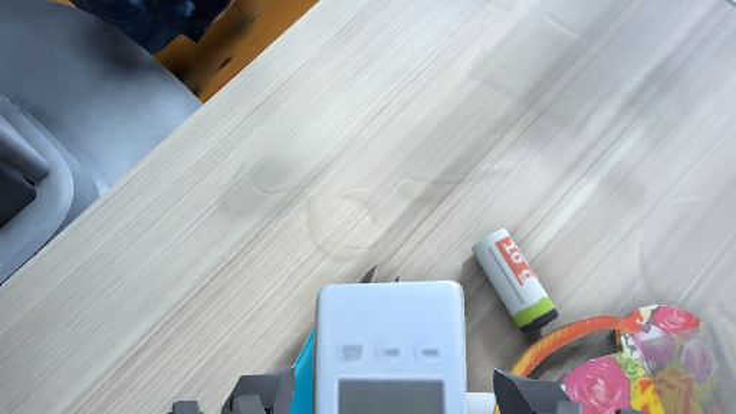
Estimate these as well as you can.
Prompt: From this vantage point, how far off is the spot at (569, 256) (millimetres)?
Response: 275 millimetres

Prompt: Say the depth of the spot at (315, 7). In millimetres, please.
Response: 308 millimetres

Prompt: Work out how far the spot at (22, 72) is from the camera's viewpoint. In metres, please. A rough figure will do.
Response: 0.80 metres

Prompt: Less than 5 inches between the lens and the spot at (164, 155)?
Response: no

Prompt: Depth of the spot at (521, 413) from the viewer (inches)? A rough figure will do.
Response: 7 inches

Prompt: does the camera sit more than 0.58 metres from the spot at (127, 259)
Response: no

